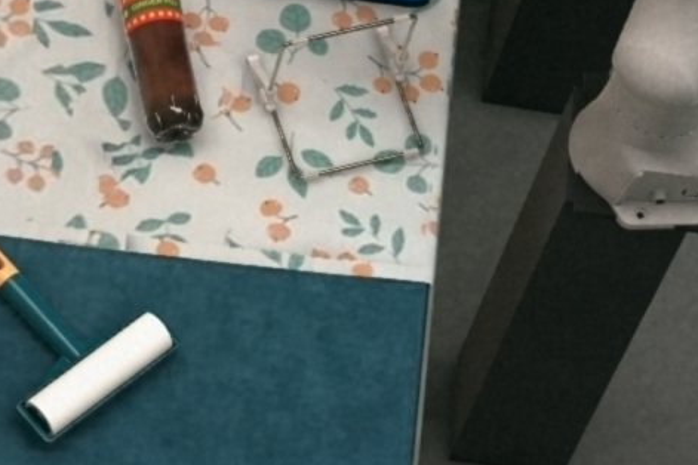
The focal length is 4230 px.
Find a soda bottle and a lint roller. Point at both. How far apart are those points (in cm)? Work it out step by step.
Soda bottle: at (162, 105), depth ≈ 444.0 cm
Lint roller: at (92, 379), depth ≈ 429.8 cm
Gap in the image plane ≈ 28.6 cm
Depth gap = 444.0 − 429.8 = 14.2 cm
Straight-line distance = √(gap in the image plane² + depth gap²) = √(28.6² + 14.2²) = 31.9 cm
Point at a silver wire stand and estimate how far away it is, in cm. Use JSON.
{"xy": [399, 70], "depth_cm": 454.5}
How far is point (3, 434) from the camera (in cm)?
430.9
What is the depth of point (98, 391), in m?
4.302
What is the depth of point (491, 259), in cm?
529.0
